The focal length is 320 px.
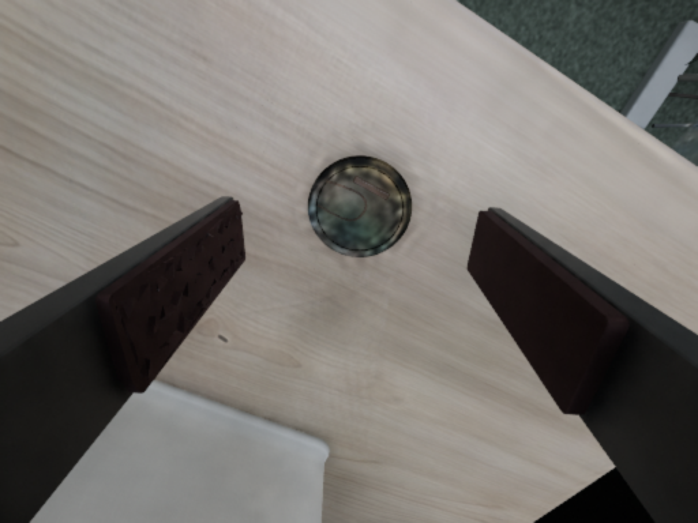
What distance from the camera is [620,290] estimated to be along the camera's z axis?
50 millimetres

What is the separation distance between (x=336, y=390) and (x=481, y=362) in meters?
0.091

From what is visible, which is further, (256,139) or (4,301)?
(4,301)

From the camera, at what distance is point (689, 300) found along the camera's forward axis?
16.5 cm

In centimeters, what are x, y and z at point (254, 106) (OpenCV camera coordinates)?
(-4.0, -6.5, 13.3)

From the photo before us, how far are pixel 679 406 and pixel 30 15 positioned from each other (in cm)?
21.3

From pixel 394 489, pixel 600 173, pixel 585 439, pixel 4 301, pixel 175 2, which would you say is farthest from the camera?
pixel 394 489

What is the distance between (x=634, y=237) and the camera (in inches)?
5.98

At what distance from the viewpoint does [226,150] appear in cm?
14.1

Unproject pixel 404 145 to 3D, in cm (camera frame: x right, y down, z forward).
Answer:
(2.4, -5.0, 13.8)

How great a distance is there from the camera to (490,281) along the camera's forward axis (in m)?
0.083

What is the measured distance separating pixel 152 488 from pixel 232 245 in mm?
153

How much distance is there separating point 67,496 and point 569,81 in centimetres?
27.7

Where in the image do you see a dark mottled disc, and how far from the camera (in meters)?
(374, 213), 0.148 meters

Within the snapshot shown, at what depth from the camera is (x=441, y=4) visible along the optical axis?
116 mm

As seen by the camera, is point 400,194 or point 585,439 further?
point 585,439

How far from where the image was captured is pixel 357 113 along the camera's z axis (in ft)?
0.436

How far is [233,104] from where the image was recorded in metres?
0.133
